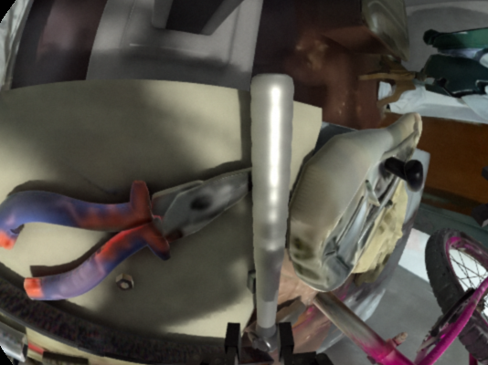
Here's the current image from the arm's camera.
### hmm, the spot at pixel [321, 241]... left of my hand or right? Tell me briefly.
Right for the spot at pixel [321, 241].

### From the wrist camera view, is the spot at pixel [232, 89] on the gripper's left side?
Yes

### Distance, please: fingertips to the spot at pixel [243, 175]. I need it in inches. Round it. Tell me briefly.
Something like 4 inches.

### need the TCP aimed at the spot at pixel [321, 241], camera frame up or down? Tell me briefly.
Up in the wrist-cam view.

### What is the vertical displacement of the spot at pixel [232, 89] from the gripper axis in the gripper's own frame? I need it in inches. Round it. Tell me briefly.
About 5 inches up.

